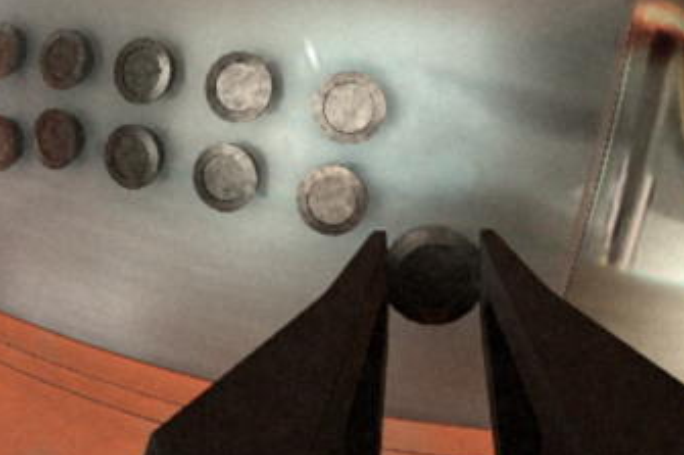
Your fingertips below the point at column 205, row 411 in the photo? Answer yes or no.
No.

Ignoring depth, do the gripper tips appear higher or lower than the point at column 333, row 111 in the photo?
In the photo, the gripper tips appear lower than the point at column 333, row 111.

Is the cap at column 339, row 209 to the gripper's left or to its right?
Easy: left.

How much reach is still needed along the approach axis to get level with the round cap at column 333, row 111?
The round cap at column 333, row 111: 57 mm.

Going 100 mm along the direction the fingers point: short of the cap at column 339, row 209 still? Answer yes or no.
No

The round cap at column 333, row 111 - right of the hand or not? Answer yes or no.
No

